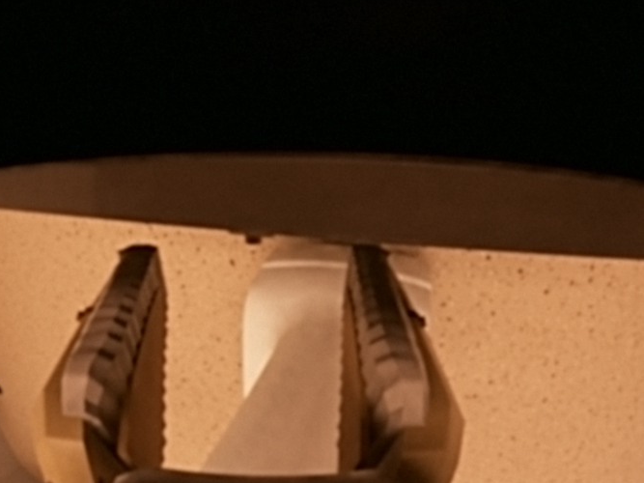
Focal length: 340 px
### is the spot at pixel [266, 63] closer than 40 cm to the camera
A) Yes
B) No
A

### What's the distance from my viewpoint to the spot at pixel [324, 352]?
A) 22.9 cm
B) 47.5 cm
B

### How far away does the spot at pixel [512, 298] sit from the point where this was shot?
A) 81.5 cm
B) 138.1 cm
A

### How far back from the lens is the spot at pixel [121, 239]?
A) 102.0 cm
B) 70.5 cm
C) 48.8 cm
A

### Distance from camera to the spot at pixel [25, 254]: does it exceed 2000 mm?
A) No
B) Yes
A

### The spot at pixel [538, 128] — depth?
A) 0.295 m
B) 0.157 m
B

